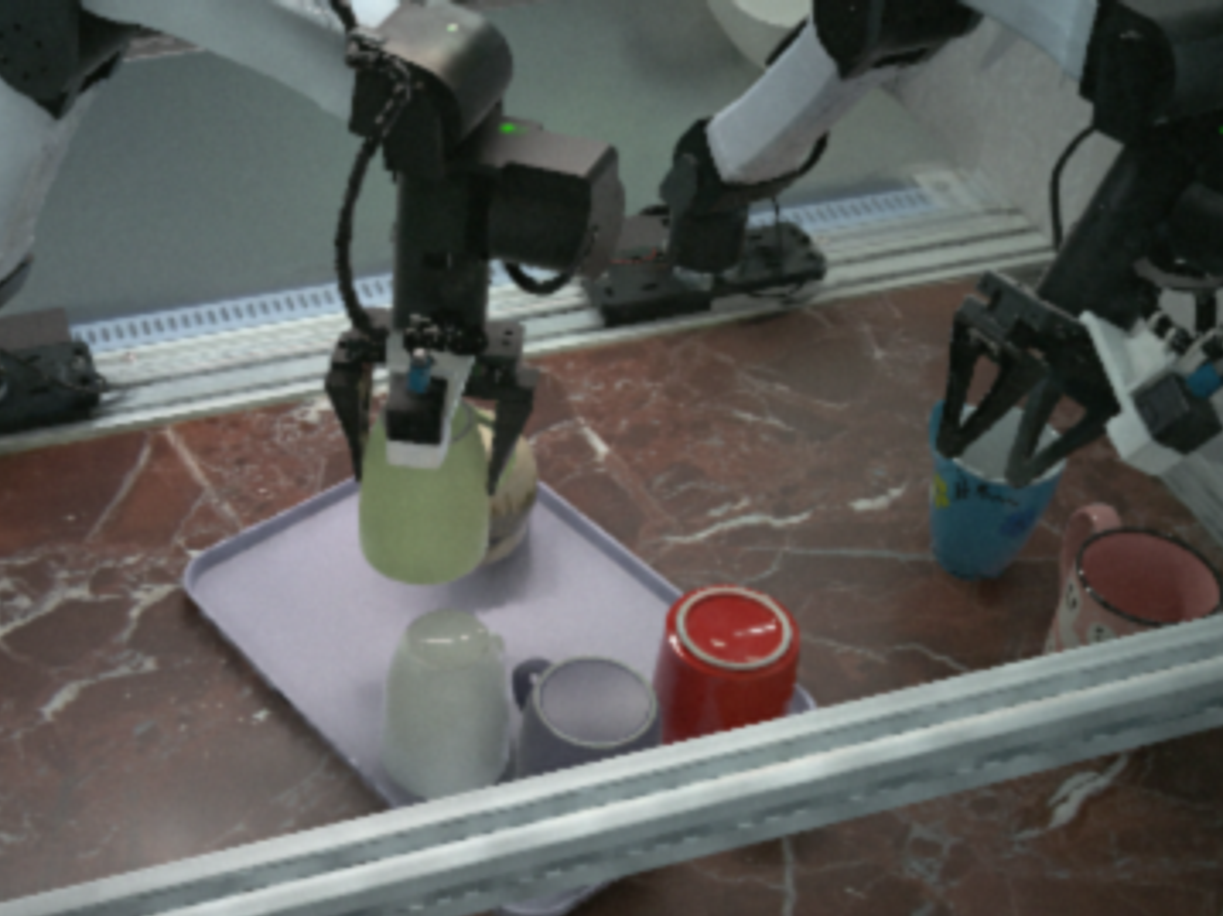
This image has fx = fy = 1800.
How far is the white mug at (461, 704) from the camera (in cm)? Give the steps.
Physical size ≈ 7.6 cm
Endpoints: (382, 704), (509, 704)
Size in pixels = 509 - 382 = 127 px
Depth = focal length · physical size / size in pixels = 1800 · 7.6 / 127 = 107.7 cm
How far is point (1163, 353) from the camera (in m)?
0.955
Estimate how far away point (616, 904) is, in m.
1.060
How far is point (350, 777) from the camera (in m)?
1.128
